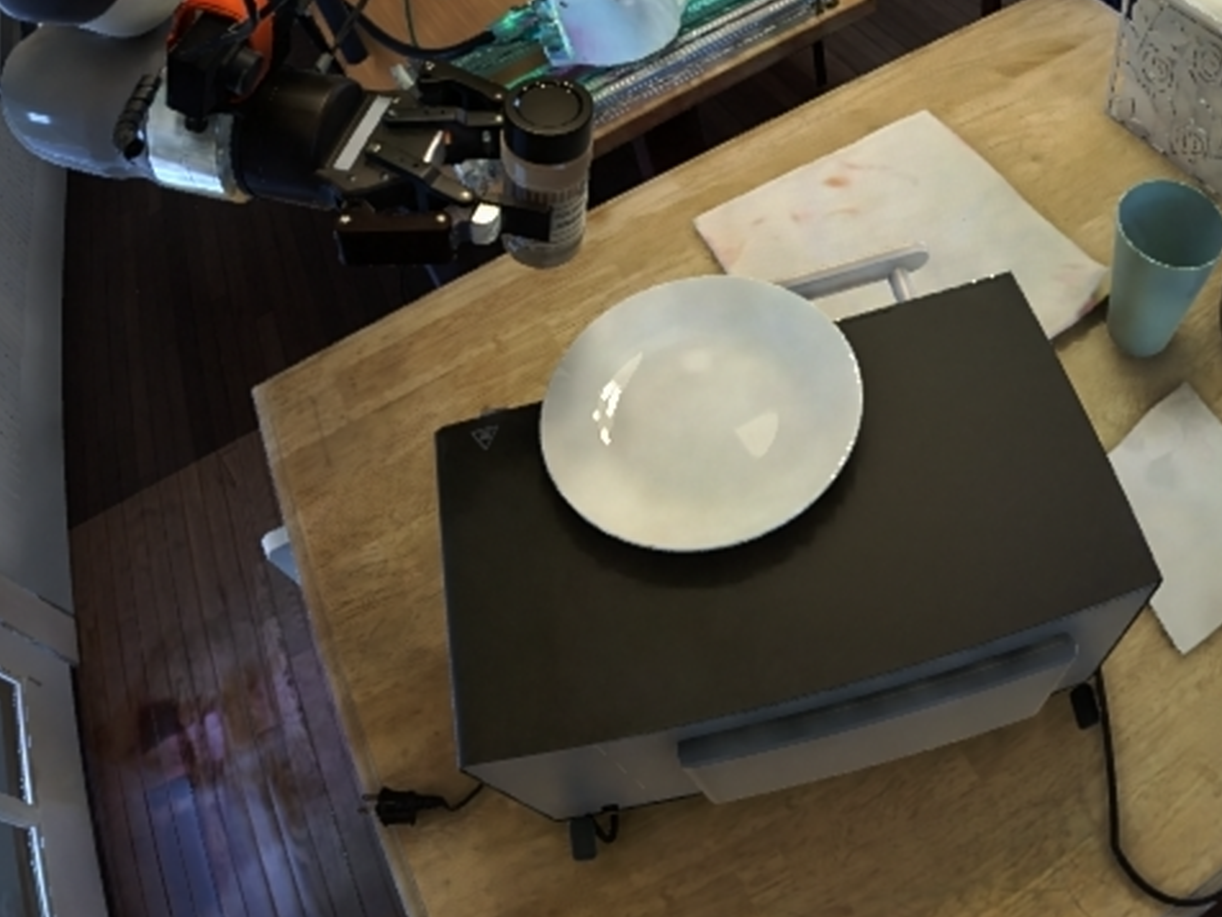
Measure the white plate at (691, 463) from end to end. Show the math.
Real size ~ 17.1 cm
Edges: (557, 485), (846, 341)
Size in the image = sqrt((846 - 557)**2 + (485 - 341)**2) = 323 px
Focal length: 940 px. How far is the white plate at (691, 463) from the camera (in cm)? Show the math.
Distance = focal length * real size / size in the image = 940 * 17.1 / 323 = 49.8 cm
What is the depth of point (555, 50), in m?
1.08
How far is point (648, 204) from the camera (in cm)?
90.7
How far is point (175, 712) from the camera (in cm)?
171.1
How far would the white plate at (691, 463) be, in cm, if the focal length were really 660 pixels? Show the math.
Distance = focal length * real size / size in the image = 660 * 17.1 / 323 = 34.9 cm
